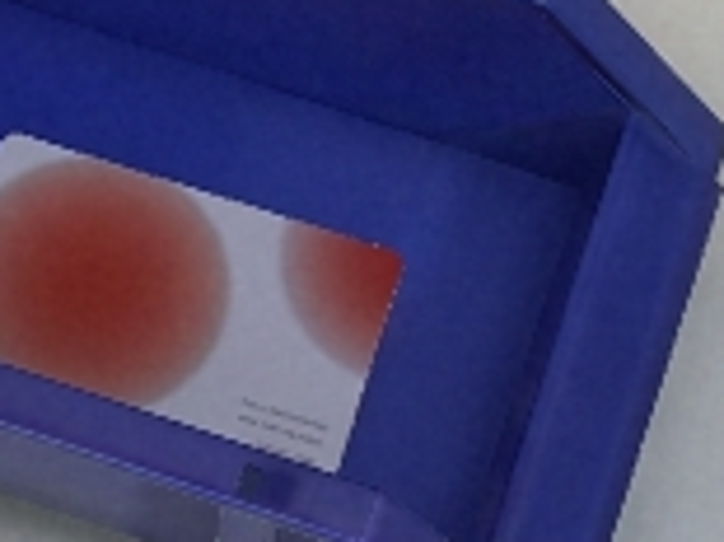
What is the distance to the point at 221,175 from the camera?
2.223 feet

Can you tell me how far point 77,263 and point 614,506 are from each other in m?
0.120

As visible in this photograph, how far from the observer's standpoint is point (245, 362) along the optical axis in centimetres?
66.2

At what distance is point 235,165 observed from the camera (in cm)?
67.8

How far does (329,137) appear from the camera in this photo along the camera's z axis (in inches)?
26.87

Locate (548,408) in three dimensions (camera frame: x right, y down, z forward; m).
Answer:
(0.035, 0.026, 0.623)

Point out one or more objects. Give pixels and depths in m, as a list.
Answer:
- blue plastic box [534, 343]: 0.662 m

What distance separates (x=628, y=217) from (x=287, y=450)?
82 mm

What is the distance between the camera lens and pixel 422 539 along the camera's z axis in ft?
1.932

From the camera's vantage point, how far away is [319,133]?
68.3cm

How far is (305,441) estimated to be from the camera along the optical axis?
657mm

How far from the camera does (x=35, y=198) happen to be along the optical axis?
0.671m

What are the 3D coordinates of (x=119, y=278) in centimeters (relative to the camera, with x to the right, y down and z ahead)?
(-4.9, 0.1, 66.6)

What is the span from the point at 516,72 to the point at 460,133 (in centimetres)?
3.5
